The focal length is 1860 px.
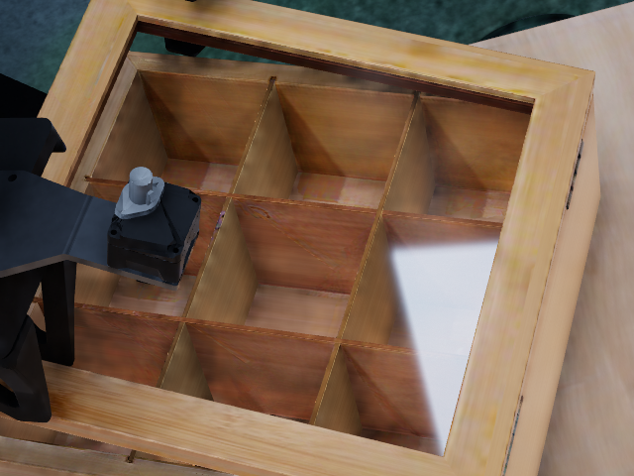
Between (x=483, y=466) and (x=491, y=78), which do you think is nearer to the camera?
(x=483, y=466)

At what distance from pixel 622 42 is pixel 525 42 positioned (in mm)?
49

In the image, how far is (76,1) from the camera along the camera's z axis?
1928 mm

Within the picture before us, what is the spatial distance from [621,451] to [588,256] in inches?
4.20

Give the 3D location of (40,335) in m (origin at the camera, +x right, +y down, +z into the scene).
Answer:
(-0.107, 0.038, 0.720)

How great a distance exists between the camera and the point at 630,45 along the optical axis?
0.941 m

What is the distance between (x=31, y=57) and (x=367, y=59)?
111.9cm

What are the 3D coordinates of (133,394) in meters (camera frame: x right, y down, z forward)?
(-0.071, 0.060, 0.720)

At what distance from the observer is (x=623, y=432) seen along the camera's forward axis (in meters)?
0.803

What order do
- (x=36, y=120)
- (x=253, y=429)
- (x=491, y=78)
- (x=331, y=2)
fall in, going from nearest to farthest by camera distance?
(x=36, y=120) < (x=253, y=429) < (x=491, y=78) < (x=331, y=2)

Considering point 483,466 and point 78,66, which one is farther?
point 78,66

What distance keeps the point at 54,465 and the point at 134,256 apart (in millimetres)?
178

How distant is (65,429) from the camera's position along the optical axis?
719 millimetres

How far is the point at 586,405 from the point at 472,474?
0.426 ft

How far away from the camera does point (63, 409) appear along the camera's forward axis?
0.715 m

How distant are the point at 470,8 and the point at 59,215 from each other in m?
1.240

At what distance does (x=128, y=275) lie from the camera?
0.614 metres

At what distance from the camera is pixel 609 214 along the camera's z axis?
877 millimetres

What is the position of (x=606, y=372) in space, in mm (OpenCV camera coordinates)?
(129, 60, 824)

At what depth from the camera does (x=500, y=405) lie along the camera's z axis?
2.358 feet

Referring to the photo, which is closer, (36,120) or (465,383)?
(36,120)

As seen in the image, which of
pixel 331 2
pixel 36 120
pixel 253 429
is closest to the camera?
pixel 36 120

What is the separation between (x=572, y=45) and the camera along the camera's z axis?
94.8cm
